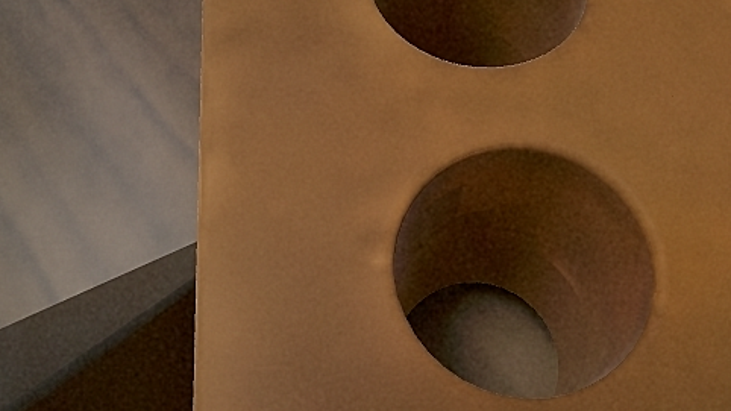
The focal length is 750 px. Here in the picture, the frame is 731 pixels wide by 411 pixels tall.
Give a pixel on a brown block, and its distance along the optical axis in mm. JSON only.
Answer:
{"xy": [363, 9], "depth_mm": 66}

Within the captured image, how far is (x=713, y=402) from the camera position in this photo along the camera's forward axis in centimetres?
5.2

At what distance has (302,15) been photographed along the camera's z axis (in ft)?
0.217

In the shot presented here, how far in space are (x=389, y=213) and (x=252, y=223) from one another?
0.010 m

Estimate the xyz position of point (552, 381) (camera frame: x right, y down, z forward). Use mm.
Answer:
(25, 23, 96)

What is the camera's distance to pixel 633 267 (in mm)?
61

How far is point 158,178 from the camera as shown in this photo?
0.109 metres

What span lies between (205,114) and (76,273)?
5.1 centimetres

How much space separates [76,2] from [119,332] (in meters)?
0.082

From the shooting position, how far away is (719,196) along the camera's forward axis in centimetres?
5.8

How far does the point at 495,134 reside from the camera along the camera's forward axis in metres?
0.061

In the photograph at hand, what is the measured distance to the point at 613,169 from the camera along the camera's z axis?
60mm

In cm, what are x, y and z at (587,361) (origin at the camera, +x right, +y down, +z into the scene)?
(2.3, 1.6, 7.4)

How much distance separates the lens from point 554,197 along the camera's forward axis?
68 mm

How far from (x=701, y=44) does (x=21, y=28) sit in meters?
0.099
